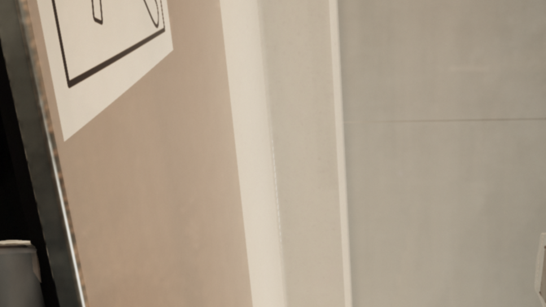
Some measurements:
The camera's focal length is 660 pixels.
I need to center on the point at column 160, row 158. Shift left or right?
Answer:
It's left for the point at column 160, row 158.
From the fingertips, how far forward (along the gripper axis) is the point at column 536, row 21? Give it in inches. No need to be exact.
Answer:
The point at column 536, row 21 is 13 inches ahead.
Relative to where the hand is now, is the point at column 536, row 21 left or right?
Answer:
Pretty sure it's right.
